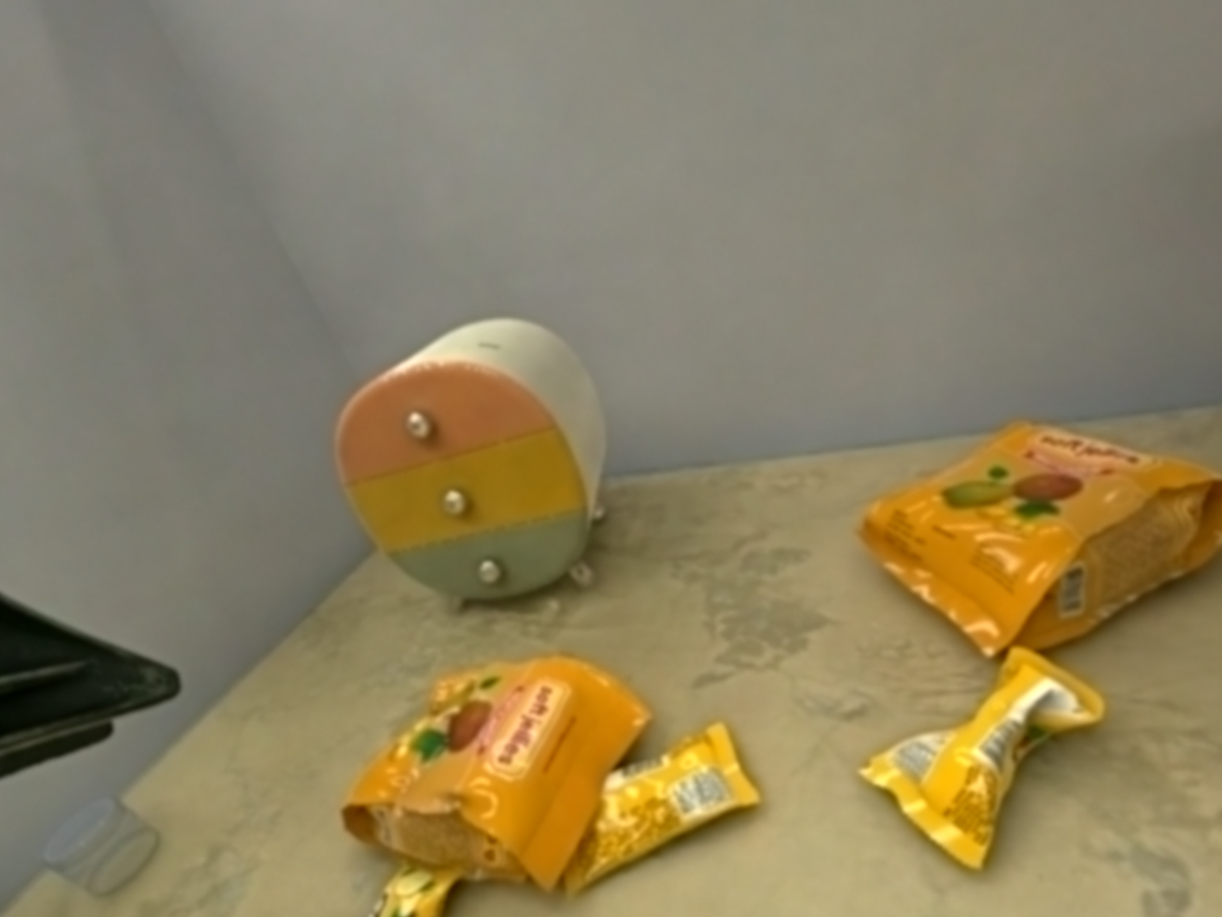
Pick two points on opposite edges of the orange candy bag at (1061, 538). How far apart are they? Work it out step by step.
Physical size ≈ 15.3 cm
Endpoints: (1000, 431), (1106, 616)
Apparent size = √((1106 − 1000)² + (616 − 431)²) = 213 px
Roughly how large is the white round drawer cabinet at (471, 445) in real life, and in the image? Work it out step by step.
Physical size ≈ 26.0 cm
Endpoints: (451, 332), (498, 596)
Apparent size = √((498 − 451)² + (596 − 332)²) = 268 px
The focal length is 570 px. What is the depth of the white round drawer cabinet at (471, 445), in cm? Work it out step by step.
Depth = focal length × physical size / apparent size = 570 × 26.0 / 268 = 55.3 cm
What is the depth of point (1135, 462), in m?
0.352
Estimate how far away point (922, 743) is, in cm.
30.3
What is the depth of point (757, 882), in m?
0.300
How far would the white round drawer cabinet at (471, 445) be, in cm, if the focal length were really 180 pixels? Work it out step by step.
Depth = focal length × physical size / apparent size = 180 × 26.0 / 268 = 17.5 cm
